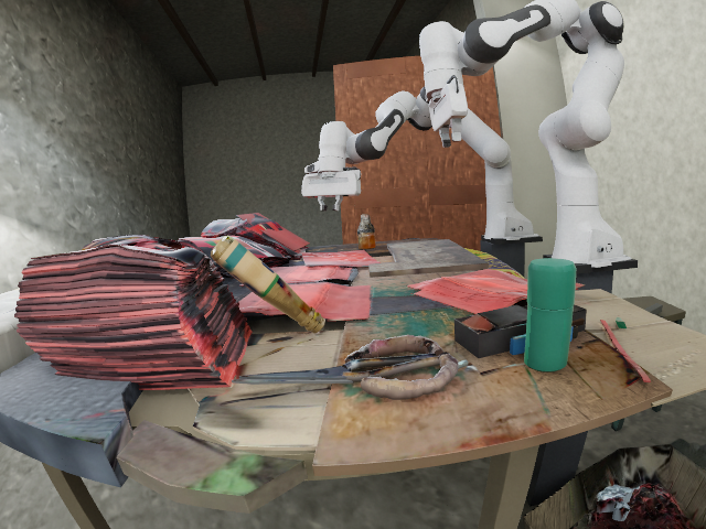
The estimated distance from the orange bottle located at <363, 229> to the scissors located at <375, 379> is 0.96 m.
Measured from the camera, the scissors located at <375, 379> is 0.32 m away.
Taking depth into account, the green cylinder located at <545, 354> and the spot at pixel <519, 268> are 1.08 m apart.
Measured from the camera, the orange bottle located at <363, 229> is 1.25 m away.
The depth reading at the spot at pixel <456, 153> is 2.17 m.
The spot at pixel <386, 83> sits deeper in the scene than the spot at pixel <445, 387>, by 1.87 m.
